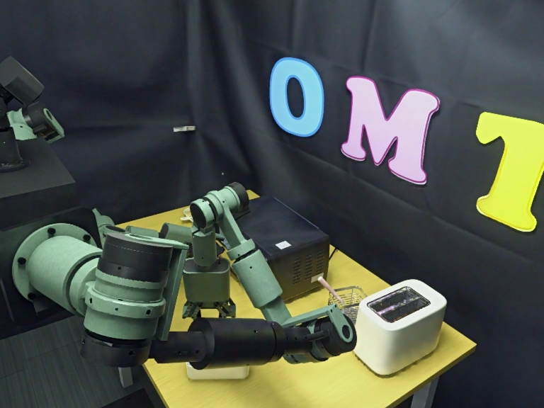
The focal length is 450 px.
Compute the depth of the white toaster at column 392, row 315 in camera coordinates. I need it in m.
1.15 m
Pixel column 74, row 13 nearer to the lens than pixel column 31, row 343?
yes
Camera-to-pixel column 207, row 40 range? I need it in m.
2.06 m
